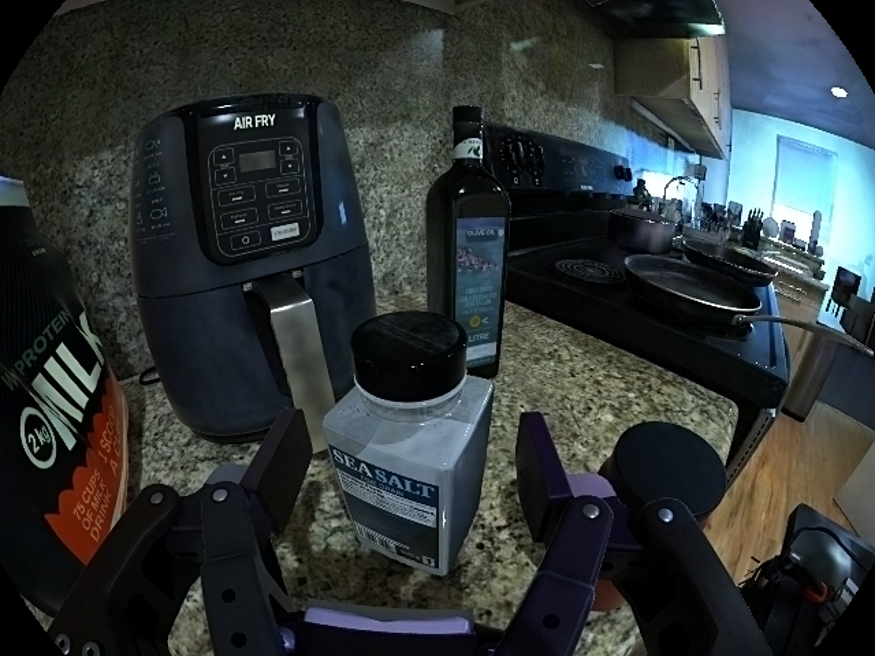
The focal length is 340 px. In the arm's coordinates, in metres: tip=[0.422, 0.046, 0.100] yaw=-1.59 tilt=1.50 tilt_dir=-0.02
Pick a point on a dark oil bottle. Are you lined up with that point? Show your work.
Dark oil bottle: at (457, 198)
Spot straight below the gripper: (424, 583)
Offset right in the image ≈ 0.027 m
Offset up in the image ≈ 0.233 m
Image right, in the arm's axes = (cos(yaw), sin(yaw)) = (cos(-1.59), sin(-1.59)) = (-0.019, -1.000)
Image up, in the arm's axes = (-sin(yaw), cos(yaw)) = (1.000, -0.019)
Move = offset right × image right + offset up × image up = 0.027 × (-0.019, -1.000) + 0.233 × (1.000, -0.019) = (0.232, -0.031) m
Target = tip + move = (0.422, 0.046) + (0.232, -0.031) = (0.654, 0.015) m
Length of the move = √(0.232² + (-0.031)²) = 0.234 m
Lined up (within 0.02 m)? 0.234 ≥ 0.02, so no
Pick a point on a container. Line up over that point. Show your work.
Container: at (388, 425)
Spot straight below the gripper: (424, 583)
Offset right in the image ≈ -0.013 m
Offset up in the image ≈ 0.025 m
Image right, in the arm's axes = (cos(yaw), sin(yaw)) = (cos(-1.59), sin(-1.59)) = (-0.019, -1.000)
Image up, in the arm's axes = (-sin(yaw), cos(yaw)) = (1.000, -0.019)
Move = offset right × image right + offset up × image up = -0.013 × (-0.019, -1.000) + 0.025 × (1.000, -0.019) = (0.025, 0.013) m
Target = tip + move = (0.422, 0.046) + (0.025, 0.013) = (0.447, 0.059) m
Length of the move = √(0.025² + 0.013²) = 0.028 m
Lined up before moving (within 0.02 m)? 0.028 ≥ 0.02, so no
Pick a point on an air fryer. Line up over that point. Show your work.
Air fryer: at (260, 211)
Spot straight below the gripper: (424, 583)
Offset right in the image ≈ -0.124 m
Offset up in the image ≈ 0.146 m
Image right, in the arm's axes = (cos(yaw), sin(yaw)) = (cos(-1.59), sin(-1.59)) = (-0.019, -1.000)
Image up, in the arm's axes = (-sin(yaw), cos(yaw)) = (1.000, -0.019)
Move = offset right × image right + offset up × image up = -0.124 × (-0.019, -1.000) + 0.146 × (1.000, -0.019) = (0.148, 0.121) m
Target = tip + move = (0.422, 0.046) + (0.148, 0.121) = (0.570, 0.167) m
Length of the move = √(0.148² + 0.121²) = 0.191 m
Lined up before moving (within 0.02 m)? 0.191 ≥ 0.02, so no
